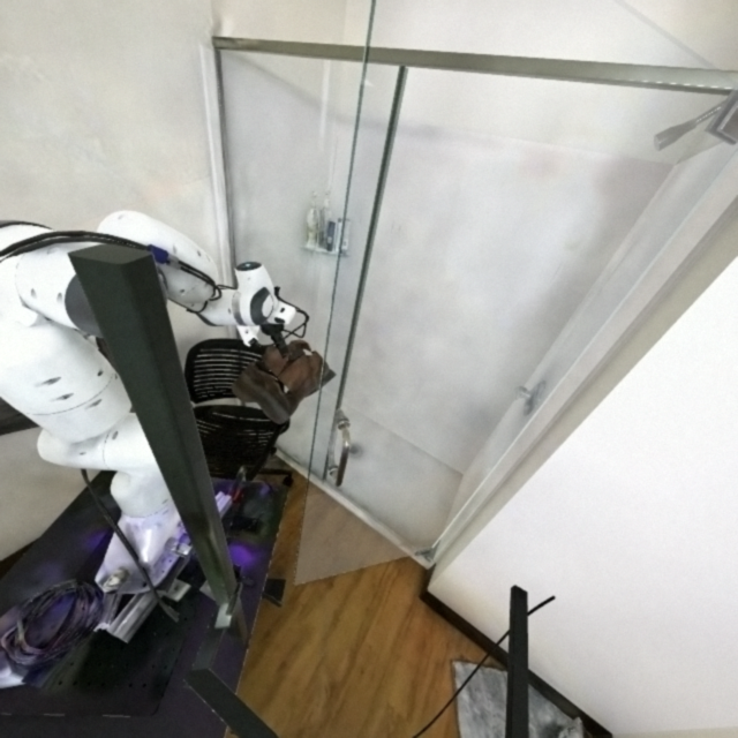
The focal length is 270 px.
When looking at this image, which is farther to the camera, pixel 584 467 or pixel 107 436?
pixel 584 467

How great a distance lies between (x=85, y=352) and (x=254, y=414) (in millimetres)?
1216

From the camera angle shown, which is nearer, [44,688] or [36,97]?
[44,688]

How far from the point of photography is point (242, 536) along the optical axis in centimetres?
80.1

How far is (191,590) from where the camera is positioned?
0.67 metres

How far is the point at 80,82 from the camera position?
754mm

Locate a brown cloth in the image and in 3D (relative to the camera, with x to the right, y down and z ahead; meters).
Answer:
[305,382], at (-0.244, 0.051, 1.040)

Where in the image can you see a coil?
(16,630)

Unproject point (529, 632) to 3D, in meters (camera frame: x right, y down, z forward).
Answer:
(0.634, 1.039, 1.076)

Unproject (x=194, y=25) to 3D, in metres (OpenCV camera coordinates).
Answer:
(-0.570, -1.120, 0.891)

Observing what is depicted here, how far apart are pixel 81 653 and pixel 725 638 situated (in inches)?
59.79

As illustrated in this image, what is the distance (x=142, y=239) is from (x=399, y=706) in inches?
68.54

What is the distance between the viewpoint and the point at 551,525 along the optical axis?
827 millimetres

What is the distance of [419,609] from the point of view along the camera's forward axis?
135.3 cm

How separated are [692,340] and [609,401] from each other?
17.8 centimetres

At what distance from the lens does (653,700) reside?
2.952 feet

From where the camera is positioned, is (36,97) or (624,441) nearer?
(624,441)

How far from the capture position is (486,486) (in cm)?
125.1

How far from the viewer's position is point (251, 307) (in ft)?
2.29
